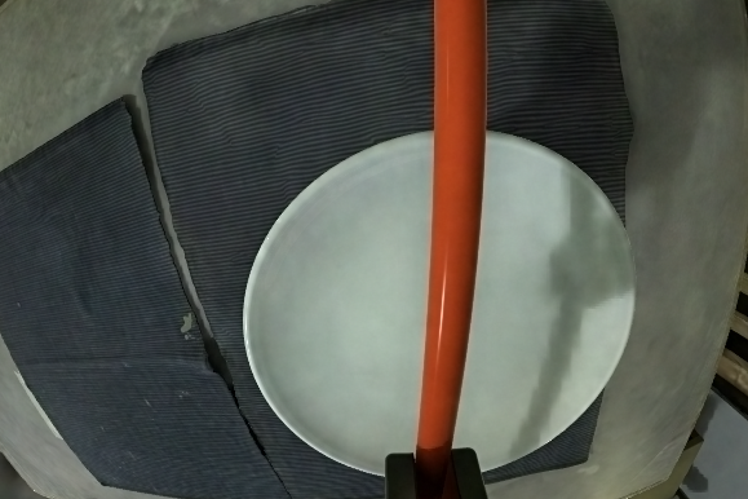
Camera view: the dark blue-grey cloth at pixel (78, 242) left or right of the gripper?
left
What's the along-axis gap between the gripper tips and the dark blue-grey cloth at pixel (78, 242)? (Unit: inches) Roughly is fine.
~7 inches
